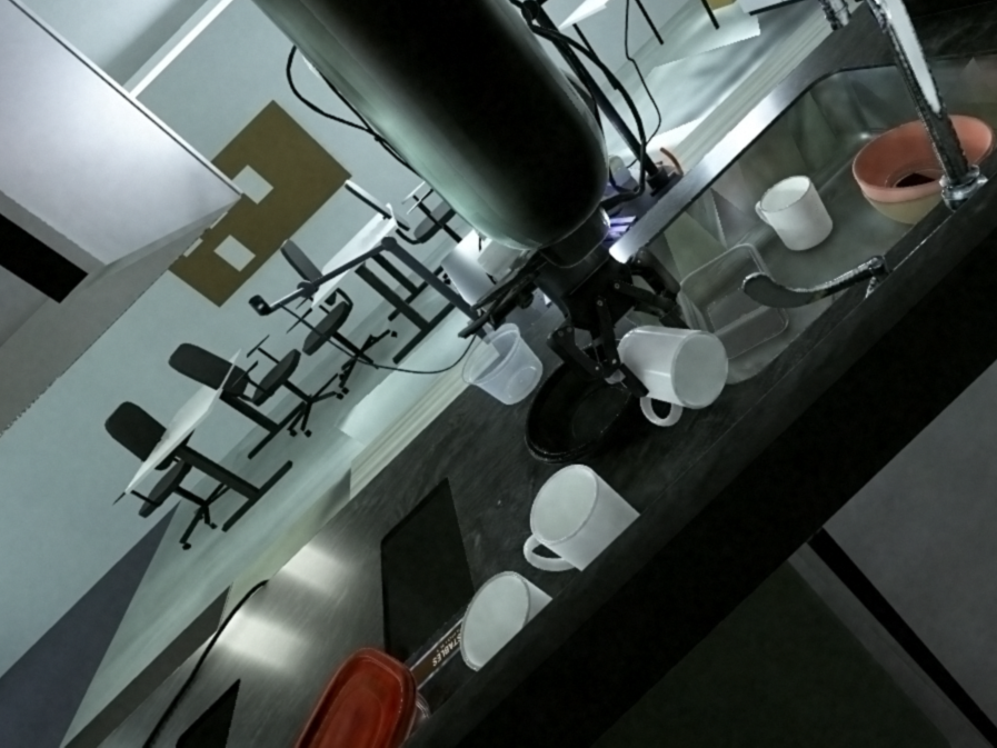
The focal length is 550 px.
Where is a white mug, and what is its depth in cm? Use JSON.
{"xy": [656, 362], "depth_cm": 49.8}
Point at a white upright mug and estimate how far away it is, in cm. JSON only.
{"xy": [559, 515], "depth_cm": 54.0}
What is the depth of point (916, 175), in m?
0.762
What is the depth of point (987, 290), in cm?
39.6
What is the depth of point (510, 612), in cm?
51.0
